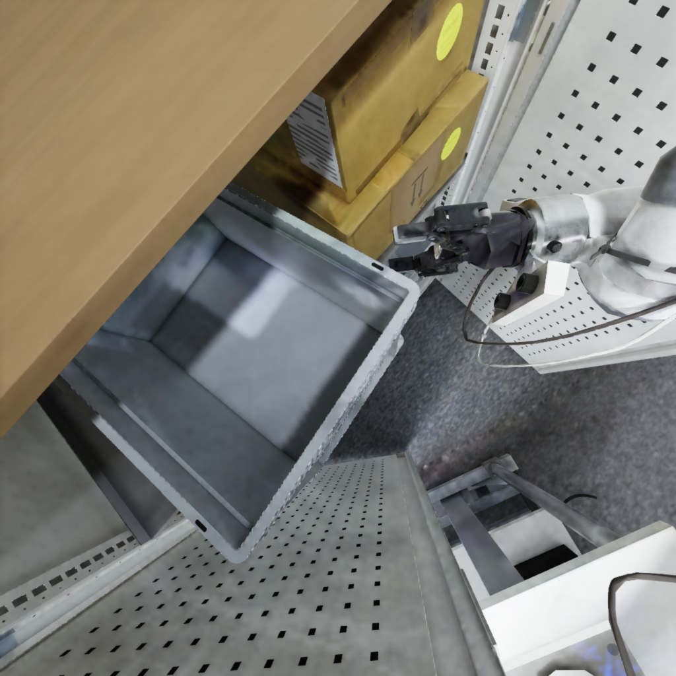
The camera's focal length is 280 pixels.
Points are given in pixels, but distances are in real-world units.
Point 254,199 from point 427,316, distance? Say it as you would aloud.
one hundred thirteen centimetres
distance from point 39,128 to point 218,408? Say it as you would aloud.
fifty-two centimetres
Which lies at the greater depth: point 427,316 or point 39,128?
point 427,316
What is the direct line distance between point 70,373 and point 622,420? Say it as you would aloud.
one hundred seventy-eight centimetres
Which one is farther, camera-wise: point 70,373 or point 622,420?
point 622,420
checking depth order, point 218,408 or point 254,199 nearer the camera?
point 254,199
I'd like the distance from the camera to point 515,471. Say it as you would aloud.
one hundred fourteen centimetres
